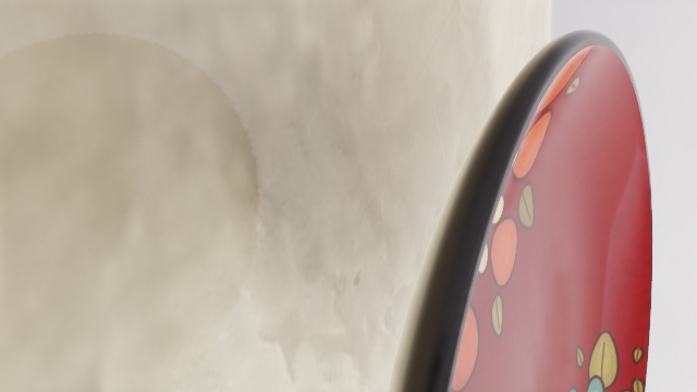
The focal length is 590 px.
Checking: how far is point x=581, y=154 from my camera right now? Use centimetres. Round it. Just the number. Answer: 15
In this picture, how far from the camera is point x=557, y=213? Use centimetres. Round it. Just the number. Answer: 15
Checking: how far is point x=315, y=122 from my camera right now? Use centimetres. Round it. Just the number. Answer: 17
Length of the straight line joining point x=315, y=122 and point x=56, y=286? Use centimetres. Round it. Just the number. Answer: 8
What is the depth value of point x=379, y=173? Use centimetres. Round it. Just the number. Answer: 21
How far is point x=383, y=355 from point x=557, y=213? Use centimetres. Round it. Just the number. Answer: 11
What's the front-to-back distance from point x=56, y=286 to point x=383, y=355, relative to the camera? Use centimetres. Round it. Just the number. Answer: 12
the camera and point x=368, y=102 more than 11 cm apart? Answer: Yes
